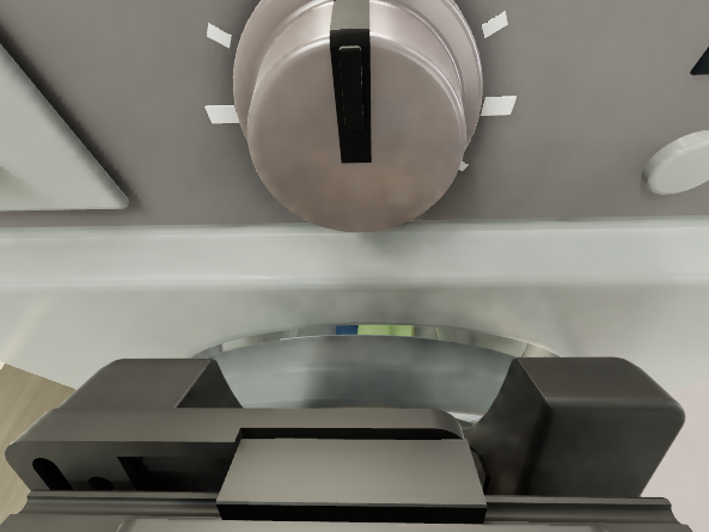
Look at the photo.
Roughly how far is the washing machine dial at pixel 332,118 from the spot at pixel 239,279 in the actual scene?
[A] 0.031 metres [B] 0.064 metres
B
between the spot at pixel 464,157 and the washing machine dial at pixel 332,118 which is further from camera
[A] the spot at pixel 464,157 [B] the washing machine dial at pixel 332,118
A
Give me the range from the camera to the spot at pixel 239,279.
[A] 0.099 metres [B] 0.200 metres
A
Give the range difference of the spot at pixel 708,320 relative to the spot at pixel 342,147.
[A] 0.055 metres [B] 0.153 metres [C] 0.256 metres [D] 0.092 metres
A
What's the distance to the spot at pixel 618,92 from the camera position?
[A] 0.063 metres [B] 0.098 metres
A
